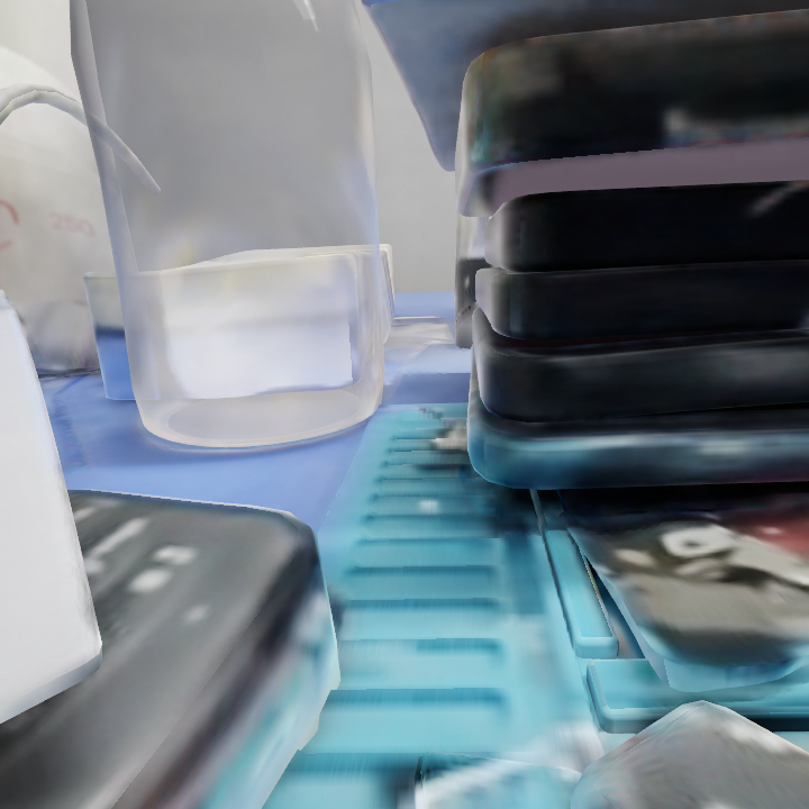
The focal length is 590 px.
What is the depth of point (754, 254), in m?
0.073
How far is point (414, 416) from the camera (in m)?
0.125
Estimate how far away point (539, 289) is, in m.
0.074
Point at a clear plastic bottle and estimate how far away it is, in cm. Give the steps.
Pixel: (262, 289)
Edges: (108, 226), (378, 211)
Span in the image = sqrt((378 - 108)^2 + (226 - 211)^2) = 270 px
True span: about 5.4 cm
Distance = focal length * true span / span in the image = 590 * 5.4 / 270 = 11.8 cm
